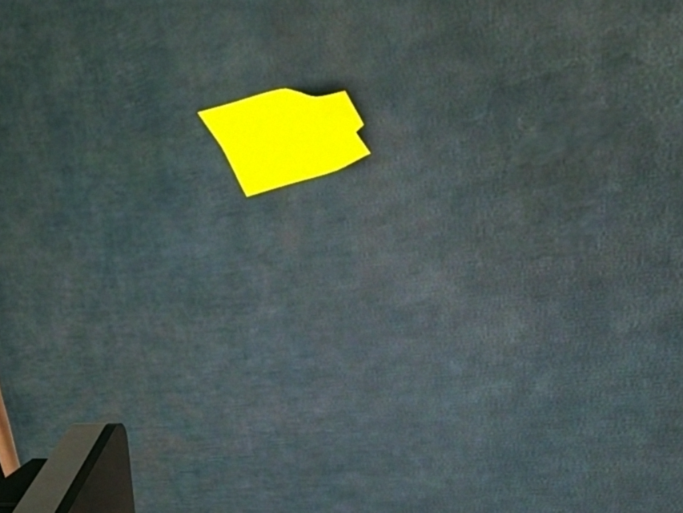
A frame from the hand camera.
Operator: For this image, determine the depth of the yellow paper note near (310,146). I need it in centimeters.
Robot: 38.2
Operator: How far into the scene is the spot at (574,248), counting from the camera? I need it in centimeters.
Robot: 40.1
Operator: What's the camera depth reading for the spot at (403,300)? I need it in centimeters.
Robot: 41.5
